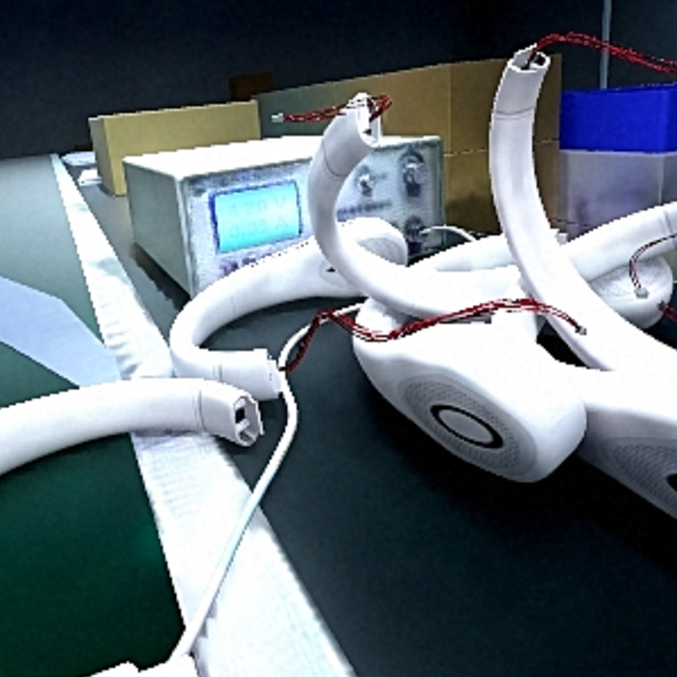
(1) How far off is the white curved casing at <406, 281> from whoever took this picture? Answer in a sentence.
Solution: I'd estimate 37.8 centimetres.
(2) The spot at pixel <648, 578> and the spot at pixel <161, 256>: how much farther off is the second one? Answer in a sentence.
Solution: I'd say 34.6 centimetres.
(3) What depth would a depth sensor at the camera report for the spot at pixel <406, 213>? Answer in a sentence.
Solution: Its depth is about 55.8 centimetres.
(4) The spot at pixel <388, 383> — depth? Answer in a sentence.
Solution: I'd estimate 29.3 centimetres.
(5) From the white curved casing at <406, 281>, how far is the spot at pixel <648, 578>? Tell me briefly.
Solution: 20.3 centimetres
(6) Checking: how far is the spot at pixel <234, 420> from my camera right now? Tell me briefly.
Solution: Depth: 28.0 centimetres.
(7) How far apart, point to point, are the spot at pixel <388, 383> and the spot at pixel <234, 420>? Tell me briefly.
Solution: Roughly 7.5 centimetres in a straight line.
